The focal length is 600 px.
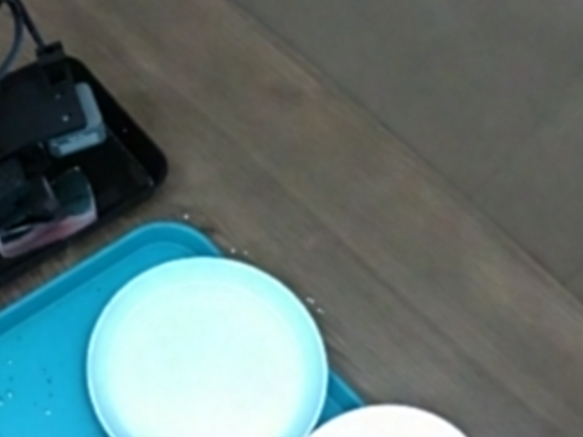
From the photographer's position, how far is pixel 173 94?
2.042 ft

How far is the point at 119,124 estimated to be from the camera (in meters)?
0.55

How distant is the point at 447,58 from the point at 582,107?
14.6cm

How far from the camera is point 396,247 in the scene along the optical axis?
60.0 cm

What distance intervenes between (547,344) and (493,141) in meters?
0.22

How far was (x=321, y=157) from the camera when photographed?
635 millimetres

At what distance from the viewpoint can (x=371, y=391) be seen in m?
0.51

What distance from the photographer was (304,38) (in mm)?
685

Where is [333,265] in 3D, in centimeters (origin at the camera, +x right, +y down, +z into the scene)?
(4.0, 4.4, 56.8)

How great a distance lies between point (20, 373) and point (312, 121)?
40.2 centimetres

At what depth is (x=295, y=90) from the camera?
677 mm

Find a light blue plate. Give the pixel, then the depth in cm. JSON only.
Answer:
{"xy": [254, 371], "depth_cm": 47.1}

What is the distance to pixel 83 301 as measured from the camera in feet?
1.55

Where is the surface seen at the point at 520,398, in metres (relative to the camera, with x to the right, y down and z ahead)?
(0.224, 0.180, 0.546)
